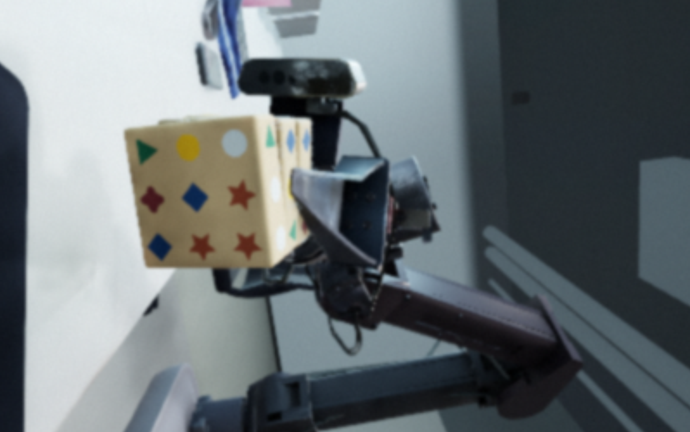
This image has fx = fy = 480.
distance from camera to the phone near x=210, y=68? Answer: 86.8cm.
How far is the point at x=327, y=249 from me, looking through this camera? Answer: 24.6cm.
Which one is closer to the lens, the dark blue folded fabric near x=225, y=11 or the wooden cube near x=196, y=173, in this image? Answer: The wooden cube.
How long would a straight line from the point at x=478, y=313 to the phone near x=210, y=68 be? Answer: 66.4cm.
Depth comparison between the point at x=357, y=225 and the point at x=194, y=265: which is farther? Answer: The point at x=357, y=225.
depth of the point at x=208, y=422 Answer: 55.5cm.
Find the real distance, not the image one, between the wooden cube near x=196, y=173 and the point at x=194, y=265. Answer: 3.7cm.
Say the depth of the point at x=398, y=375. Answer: 55.3cm.
